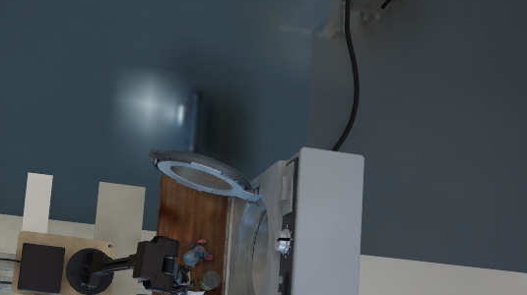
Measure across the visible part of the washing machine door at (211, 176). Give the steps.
Actual size ≈ 25.0 cm
Endpoints: (148, 155), (254, 191)
Apparent size = √((254 - 148)² + (191 - 155)²) = 112 px
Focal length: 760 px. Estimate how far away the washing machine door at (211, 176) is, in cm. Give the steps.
Distance = focal length · actual size / apparent size = 760 · 25.0 / 112 = 169.6 cm
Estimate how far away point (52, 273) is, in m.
1.668
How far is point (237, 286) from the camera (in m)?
1.799
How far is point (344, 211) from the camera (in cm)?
148.3
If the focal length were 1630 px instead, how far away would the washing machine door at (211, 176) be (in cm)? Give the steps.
Distance = focal length · actual size / apparent size = 1630 · 25.0 / 112 = 363.8 cm
